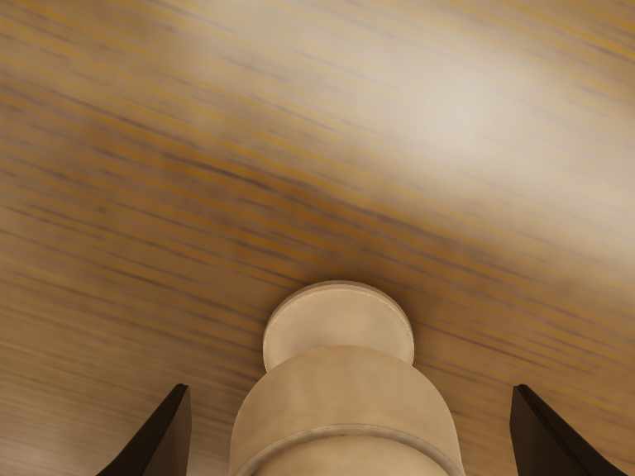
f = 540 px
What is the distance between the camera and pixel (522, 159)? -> It's roughly 5.2in from the lens.
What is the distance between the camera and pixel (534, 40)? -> It's roughly 4.7in from the lens.
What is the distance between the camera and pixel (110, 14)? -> It's roughly 4.7in from the lens.
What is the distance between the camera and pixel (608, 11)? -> It's roughly 4.6in from the lens.
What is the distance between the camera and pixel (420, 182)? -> It's roughly 5.2in from the lens.
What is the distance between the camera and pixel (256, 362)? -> It's roughly 6.1in from the lens.
